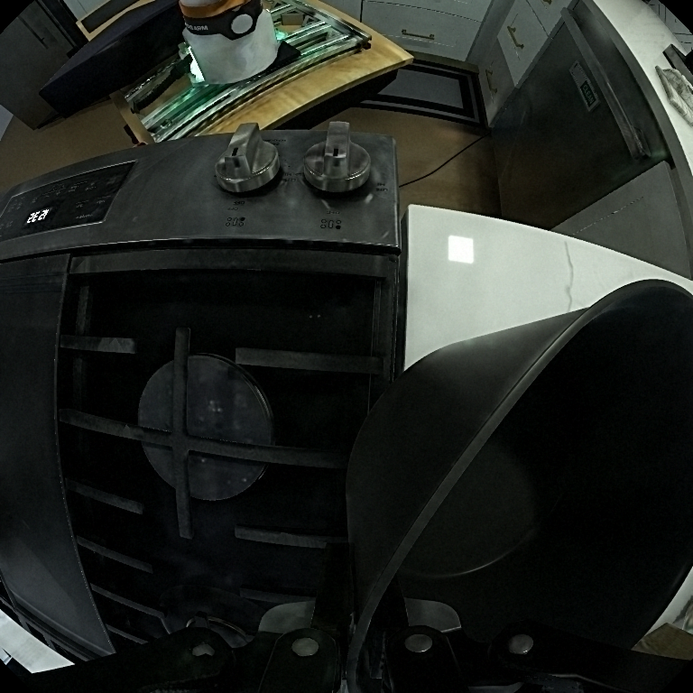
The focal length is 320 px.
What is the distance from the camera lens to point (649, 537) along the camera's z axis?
0.089 meters

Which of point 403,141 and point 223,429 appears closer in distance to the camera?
point 223,429

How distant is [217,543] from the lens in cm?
22.3

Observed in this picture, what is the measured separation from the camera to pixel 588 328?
0.326ft

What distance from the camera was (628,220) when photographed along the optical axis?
0.437m

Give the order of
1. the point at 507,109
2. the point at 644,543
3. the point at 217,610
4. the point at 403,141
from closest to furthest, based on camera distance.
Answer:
1. the point at 644,543
2. the point at 217,610
3. the point at 507,109
4. the point at 403,141

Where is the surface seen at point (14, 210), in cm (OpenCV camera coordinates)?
(-42.1, -17.2, 22.3)

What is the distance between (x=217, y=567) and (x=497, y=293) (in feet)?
1.076

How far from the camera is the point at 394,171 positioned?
23.4 cm

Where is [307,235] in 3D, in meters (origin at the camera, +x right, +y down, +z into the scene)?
(-0.027, -0.076, 0.210)

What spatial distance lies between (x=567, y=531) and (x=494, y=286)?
0.592ft

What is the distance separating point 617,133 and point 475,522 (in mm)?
814

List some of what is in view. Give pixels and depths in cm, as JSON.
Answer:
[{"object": "black stove cooktop", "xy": [386, 269], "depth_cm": 19.4}, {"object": "range knob", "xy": [342, 175], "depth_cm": 20.1}]

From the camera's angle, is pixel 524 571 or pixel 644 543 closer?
pixel 644 543

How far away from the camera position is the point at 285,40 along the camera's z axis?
1.355 feet

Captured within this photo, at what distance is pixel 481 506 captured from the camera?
6.17 inches

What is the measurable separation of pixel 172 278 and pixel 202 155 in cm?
12.4

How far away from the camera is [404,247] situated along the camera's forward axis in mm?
233
